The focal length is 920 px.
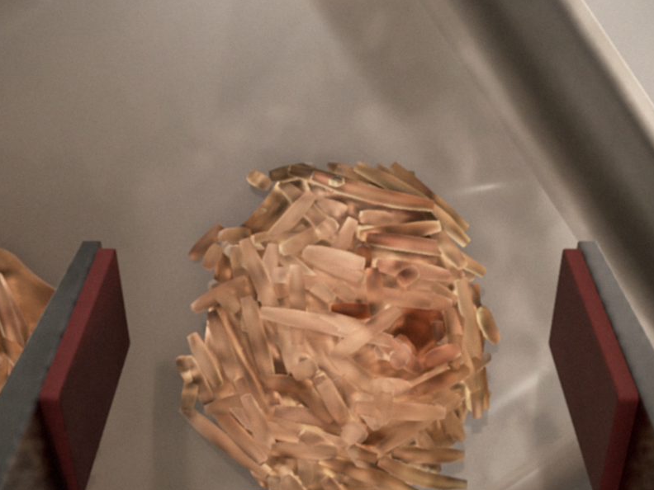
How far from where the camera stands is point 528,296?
226 mm

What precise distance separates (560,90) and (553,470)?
0.300 feet

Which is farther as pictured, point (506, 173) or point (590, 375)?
point (506, 173)

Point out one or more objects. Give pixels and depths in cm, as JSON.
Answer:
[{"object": "shredded filling ball", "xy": [368, 364], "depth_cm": 19.0}]

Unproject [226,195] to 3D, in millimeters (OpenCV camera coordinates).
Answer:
(-25, -12, 227)

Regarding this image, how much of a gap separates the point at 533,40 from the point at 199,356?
0.356 feet

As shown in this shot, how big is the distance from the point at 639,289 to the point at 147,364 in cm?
12.1

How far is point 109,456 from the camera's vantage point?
22.5 centimetres

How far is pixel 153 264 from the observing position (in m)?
0.227

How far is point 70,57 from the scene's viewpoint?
0.229m

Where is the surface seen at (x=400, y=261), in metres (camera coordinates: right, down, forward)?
(0.016, 0.004, 0.196)

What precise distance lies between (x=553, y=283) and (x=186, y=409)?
94 millimetres

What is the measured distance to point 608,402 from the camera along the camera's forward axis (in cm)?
14.3

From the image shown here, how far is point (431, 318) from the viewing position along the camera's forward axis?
0.202 m

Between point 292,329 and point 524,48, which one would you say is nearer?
point 292,329

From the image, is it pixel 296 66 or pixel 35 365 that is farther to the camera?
pixel 296 66

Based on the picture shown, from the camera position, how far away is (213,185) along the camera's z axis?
8.96 inches

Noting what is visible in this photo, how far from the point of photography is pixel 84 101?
0.229 m
